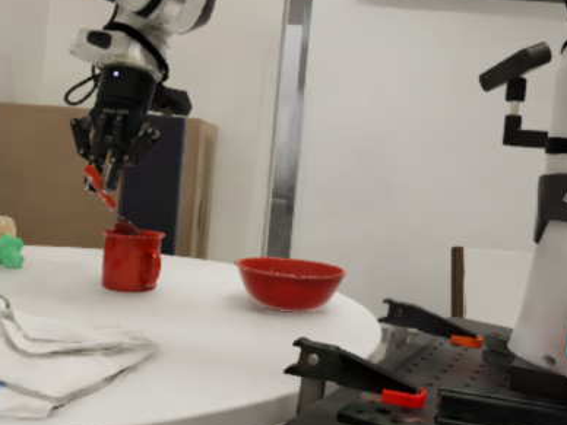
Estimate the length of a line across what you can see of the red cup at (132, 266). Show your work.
Physical span ≈ 7.9 cm
Edges: (132, 236), (132, 292)
Apparent span = 292 − 236 = 56 px
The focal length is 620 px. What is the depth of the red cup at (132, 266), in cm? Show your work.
Depth = focal length × physical span / apparent span = 620 × 7.9 / 56 = 87.5 cm
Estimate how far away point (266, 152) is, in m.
1.929
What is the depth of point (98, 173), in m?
0.820
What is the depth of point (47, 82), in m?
1.980
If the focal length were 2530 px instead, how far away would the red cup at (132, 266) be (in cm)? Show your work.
Depth = focal length × physical span / apparent span = 2530 × 7.9 / 56 = 356.9 cm
